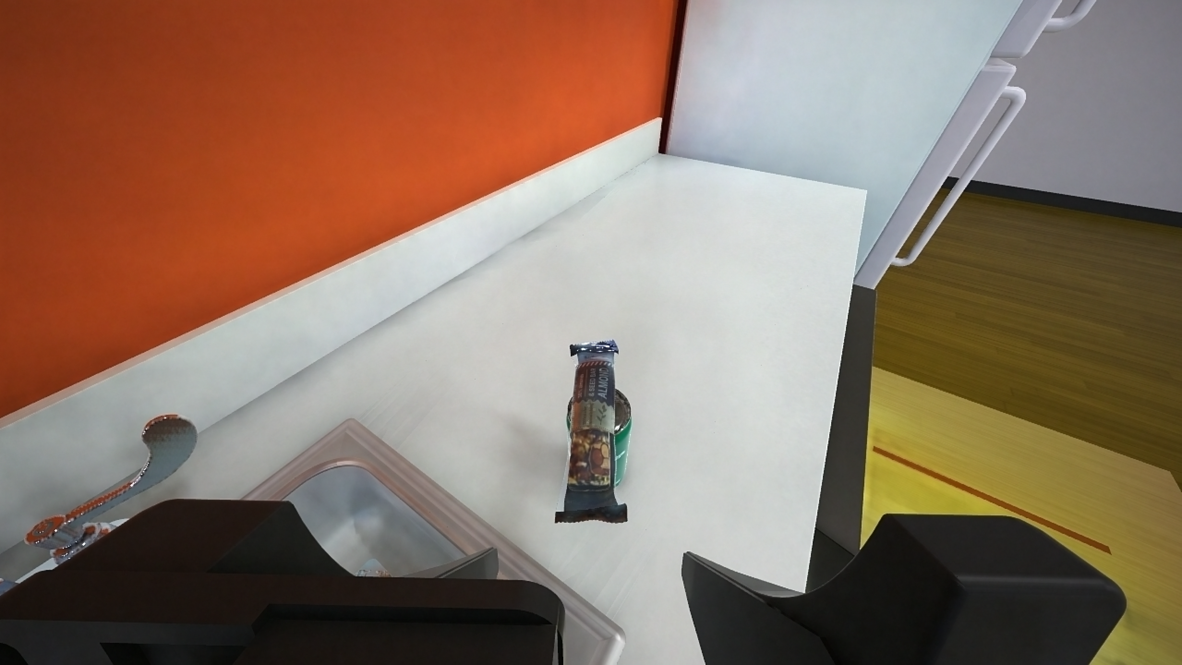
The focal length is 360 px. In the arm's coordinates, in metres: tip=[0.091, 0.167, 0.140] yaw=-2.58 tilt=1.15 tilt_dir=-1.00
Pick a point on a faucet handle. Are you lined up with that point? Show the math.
Faucet handle: pixel (168, 453)
Spot straight below the gripper: (590, 636)
Error right in the image ≈ -0.358 m
Error up in the image ≈ 0.100 m
Image right, in the arm's axes = (cos(yaw), sin(yaw)) = (cos(-2.58), sin(-2.58)) = (-0.846, -0.533)
Image up, in the arm's axes = (-sin(yaw), cos(yaw)) = (0.533, -0.846)
Move = error right × image right + error up × image up = -0.358 × (-0.846, -0.533) + 0.100 × (0.533, -0.846) = (0.356, 0.106) m
New position = tip + move = (0.091, 0.167) + (0.356, 0.106) = (0.447, 0.273) m
Length of the move = √(0.356² + 0.106²) = 0.371 m
Lined up (within 0.02 m)? 0.371 ≥ 0.02, so no
